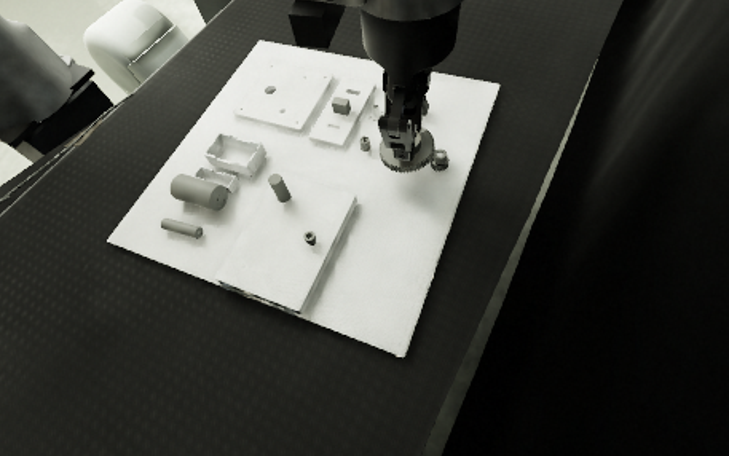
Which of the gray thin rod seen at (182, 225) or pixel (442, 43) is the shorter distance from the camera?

pixel (442, 43)

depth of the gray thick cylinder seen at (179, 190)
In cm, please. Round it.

47

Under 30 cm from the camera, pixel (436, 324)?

No

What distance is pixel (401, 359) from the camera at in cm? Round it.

38

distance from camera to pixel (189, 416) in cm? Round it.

38

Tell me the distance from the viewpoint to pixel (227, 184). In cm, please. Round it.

50

